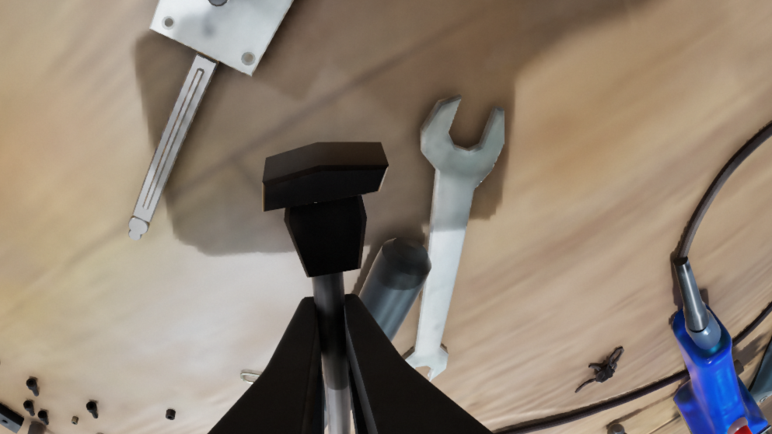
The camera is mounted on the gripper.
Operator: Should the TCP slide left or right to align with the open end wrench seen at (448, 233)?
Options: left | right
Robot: right
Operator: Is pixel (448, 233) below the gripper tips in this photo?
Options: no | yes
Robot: no
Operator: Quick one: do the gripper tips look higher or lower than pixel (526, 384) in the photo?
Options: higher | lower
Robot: higher
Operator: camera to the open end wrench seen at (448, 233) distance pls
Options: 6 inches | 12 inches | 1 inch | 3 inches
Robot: 6 inches
